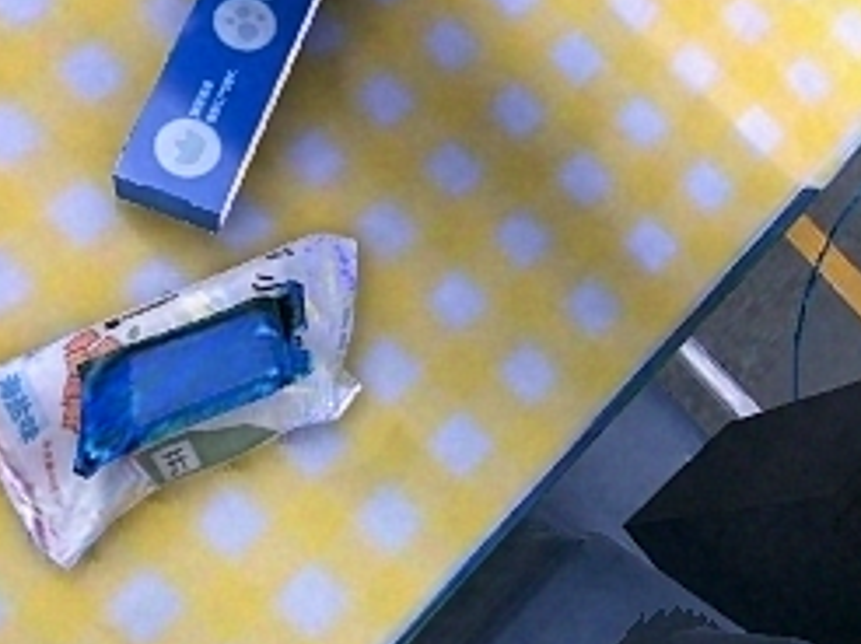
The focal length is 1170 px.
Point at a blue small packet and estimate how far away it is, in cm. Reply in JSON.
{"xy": [173, 372], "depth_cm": 52.1}
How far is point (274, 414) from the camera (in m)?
0.564
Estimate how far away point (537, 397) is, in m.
0.631
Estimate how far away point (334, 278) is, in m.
0.603
